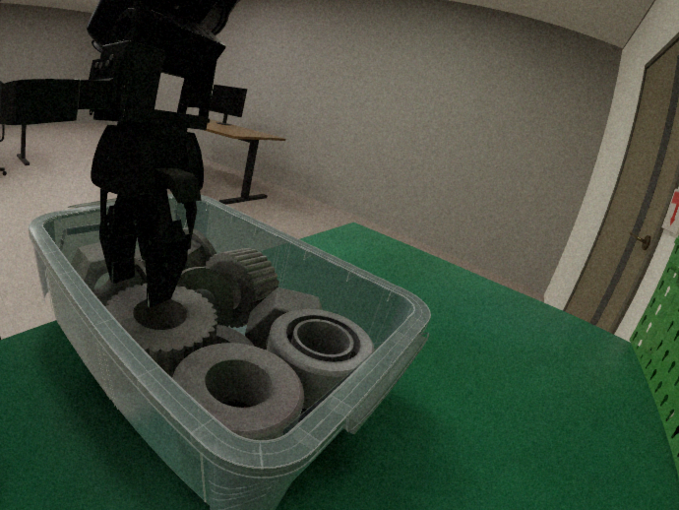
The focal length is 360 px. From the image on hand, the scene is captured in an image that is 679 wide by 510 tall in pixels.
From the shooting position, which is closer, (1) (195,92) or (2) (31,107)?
(2) (31,107)

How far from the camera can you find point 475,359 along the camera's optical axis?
1.763 feet

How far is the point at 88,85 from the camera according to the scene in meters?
0.176

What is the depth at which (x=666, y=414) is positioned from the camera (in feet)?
1.376

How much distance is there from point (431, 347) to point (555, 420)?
23.0 cm

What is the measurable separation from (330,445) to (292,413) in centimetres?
13.2

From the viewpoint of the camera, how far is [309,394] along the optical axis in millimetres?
291

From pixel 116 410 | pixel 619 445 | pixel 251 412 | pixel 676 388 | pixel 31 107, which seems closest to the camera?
pixel 31 107

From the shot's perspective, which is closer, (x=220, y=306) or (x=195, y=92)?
(x=195, y=92)

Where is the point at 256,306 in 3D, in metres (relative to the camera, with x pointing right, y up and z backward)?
(-0.100, -0.062, -0.422)

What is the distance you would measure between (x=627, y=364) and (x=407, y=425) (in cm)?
61.7

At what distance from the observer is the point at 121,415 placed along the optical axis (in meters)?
0.286

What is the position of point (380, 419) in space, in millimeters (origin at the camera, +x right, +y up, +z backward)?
(47, -189, -382)

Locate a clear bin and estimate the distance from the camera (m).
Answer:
[255, 470], 0.159 m

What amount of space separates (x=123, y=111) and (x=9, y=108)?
0.281 ft

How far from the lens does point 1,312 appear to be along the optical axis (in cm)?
125.2

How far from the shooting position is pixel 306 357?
0.962 ft

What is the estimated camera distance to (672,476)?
0.999 feet
